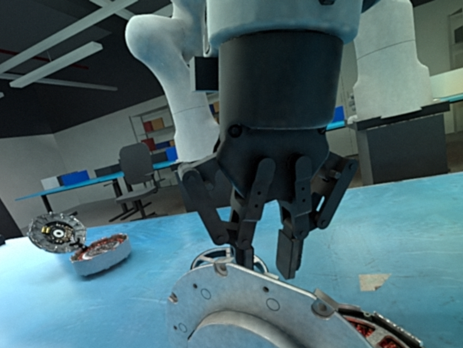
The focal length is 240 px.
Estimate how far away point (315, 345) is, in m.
0.08
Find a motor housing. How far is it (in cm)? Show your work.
Position in the image: (60, 237)
Edges: (28, 229), (121, 260)
Size in the image = sqrt((121 - 28)^2 + (260 - 229)^2) = 98 px
Actual size ≈ 17.4 cm
Depth = focal length * actual size / size in the image = 240 * 17.4 / 98 = 42.6 cm
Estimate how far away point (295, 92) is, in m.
0.13
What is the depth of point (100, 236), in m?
0.63
